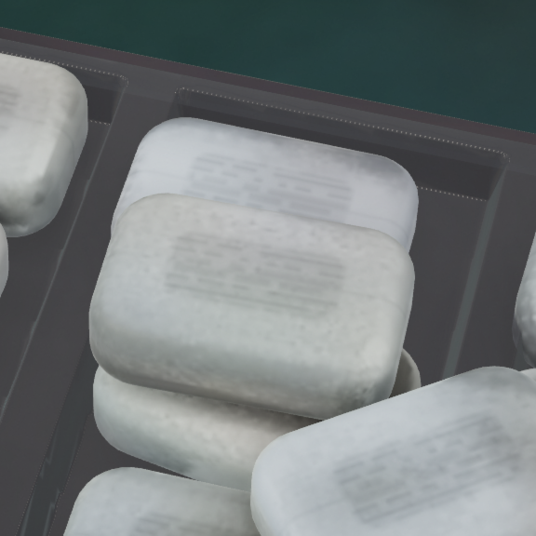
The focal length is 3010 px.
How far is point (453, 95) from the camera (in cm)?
200.3
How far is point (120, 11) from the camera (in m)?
2.043
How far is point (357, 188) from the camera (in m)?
0.933
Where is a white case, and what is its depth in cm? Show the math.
Pixel: (193, 267)
Endpoints: (97, 278), (405, 334)
Size in the image = sqrt((405 - 97)^2 + (334 - 278)^2) = 313 px
Real size ≈ 9.1 cm
Distance = focal length * real size / size in the image = 3010 * 9.1 / 313 = 87.5 cm
